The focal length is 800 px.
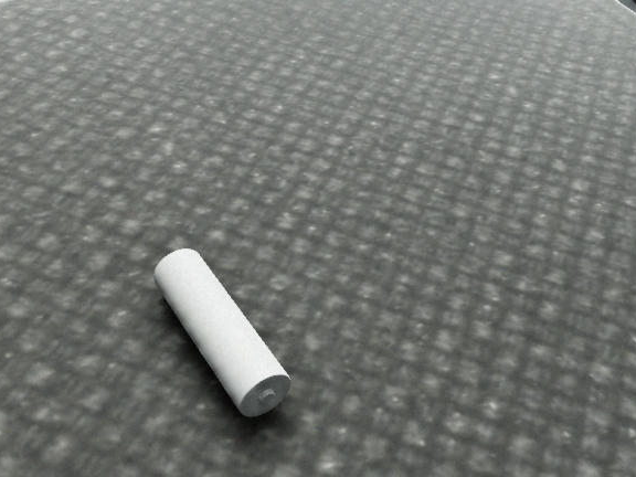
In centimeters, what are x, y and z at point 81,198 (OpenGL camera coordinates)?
(-7.5, 1.3, -25.3)

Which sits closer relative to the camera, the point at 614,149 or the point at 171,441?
the point at 171,441

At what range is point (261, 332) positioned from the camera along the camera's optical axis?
0.219m

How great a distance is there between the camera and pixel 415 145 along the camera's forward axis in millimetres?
291

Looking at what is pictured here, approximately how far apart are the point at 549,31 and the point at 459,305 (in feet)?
0.613

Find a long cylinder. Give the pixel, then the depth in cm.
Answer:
(189, 298), 20.8 cm

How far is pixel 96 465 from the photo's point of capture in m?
0.185

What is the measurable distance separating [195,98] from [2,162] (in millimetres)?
75

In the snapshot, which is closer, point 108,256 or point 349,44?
point 108,256

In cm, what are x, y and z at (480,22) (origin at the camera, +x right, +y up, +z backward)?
(7.5, 9.9, -36.7)

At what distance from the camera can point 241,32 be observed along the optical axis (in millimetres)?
340

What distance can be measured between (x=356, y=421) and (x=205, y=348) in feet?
0.138

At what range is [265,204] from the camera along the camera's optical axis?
0.850 feet

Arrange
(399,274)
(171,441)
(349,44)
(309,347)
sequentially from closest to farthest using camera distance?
(171,441) < (309,347) < (399,274) < (349,44)

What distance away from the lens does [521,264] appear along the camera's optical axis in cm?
24.9

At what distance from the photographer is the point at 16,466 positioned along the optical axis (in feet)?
0.601

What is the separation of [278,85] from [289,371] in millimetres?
139

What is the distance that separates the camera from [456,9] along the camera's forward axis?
0.375 metres
